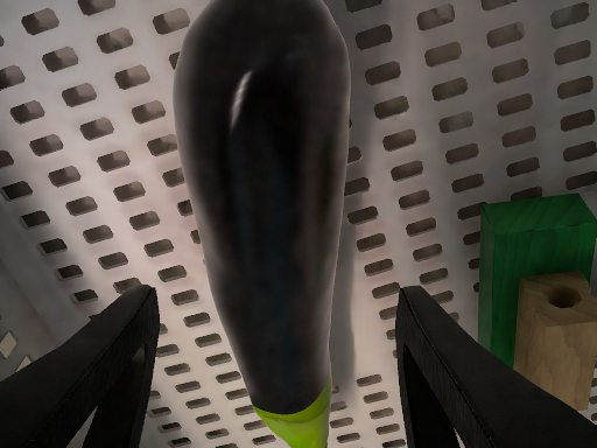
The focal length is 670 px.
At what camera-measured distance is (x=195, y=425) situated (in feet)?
0.837

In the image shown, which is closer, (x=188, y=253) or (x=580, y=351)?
(x=580, y=351)

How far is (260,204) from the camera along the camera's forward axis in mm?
151

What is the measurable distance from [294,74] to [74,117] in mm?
80

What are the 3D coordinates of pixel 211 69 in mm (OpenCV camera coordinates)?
(-17, -31, 133)

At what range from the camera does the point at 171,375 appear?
23.9 cm

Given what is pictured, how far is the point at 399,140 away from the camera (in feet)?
0.642

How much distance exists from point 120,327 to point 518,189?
12.8 centimetres

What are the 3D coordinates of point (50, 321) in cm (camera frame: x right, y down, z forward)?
(-8.1, 3.2, 21.7)

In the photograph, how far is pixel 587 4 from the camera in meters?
0.174

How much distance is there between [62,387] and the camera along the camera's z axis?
0.102m

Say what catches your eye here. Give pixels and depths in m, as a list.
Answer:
- black long food [259, 78]: 0.129 m

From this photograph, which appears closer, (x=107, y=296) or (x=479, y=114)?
(x=479, y=114)

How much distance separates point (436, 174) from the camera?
197mm

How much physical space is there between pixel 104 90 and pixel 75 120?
0.042 ft

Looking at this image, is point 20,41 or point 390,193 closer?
point 20,41

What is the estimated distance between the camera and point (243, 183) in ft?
0.481

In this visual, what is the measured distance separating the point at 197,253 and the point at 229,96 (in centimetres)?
8.6
